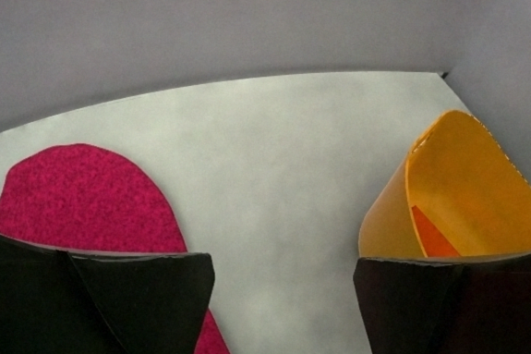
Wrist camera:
Relative to the jaws, the side-to-side position of the point at (440, 156) is 19 centimetres to the right.
Ignoring sideways offset, the point at (440, 156) is ahead of the fingertips along the gripper's axis by 22 centimetres.
The side offset from the fingertips to the point at (64, 123) works out to 29 centimetres to the left.
